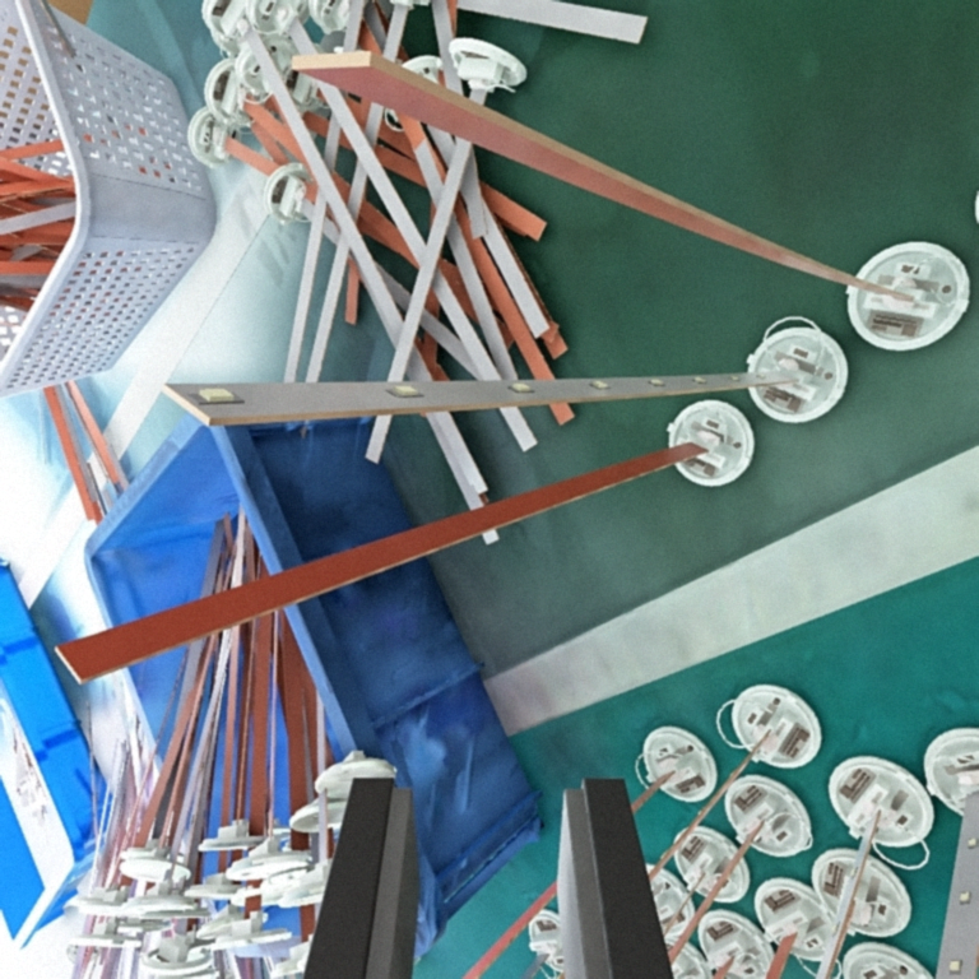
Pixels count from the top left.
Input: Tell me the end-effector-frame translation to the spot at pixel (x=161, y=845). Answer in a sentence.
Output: The displacement from the fingertips to the spot at pixel (x=161, y=845) in the end-effector frame is 21.2 centimetres left, 30.7 centimetres down and 20.5 centimetres forward.
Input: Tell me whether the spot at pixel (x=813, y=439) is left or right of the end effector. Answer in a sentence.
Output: Relative to my fingers, the spot at pixel (x=813, y=439) is on my right.
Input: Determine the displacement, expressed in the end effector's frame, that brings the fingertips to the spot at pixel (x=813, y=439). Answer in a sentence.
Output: The fingertips will meet the spot at pixel (x=813, y=439) after a gripper-frame move of 14.7 centimetres right, 2.1 centimetres down and 21.0 centimetres forward.
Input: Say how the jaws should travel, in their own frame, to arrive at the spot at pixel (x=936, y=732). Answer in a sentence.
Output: Using the gripper's own axes, the move from the fingertips to the spot at pixel (x=936, y=732) is 19.5 centimetres right, 12.8 centimetres down and 13.8 centimetres forward.
